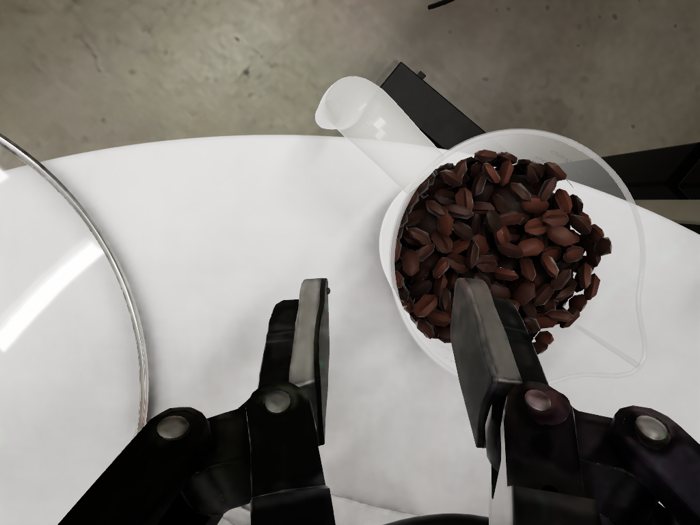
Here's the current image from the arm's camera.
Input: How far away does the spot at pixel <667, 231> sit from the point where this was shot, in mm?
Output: 265
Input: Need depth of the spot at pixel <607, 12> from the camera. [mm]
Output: 940
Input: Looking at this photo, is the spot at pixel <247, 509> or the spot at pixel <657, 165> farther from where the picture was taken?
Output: spot at pixel <657, 165>
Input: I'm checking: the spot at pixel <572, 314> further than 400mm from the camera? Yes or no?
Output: no
